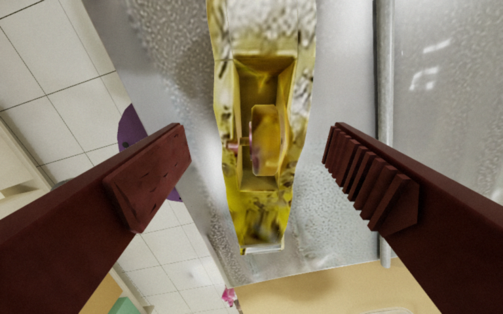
range to the thin grey rod at x=383, y=9 from gripper tips (inches): 5.2
sideways alignment to point x=383, y=27 (inches; count left as positive): -3.5
end effector to the yellow tape dispenser at x=279, y=40 axial (inches): 0.6
TCP aim correction toward the yellow tape dispenser at x=279, y=40 (inches; positive means left and up): [-0.4, 1.8]
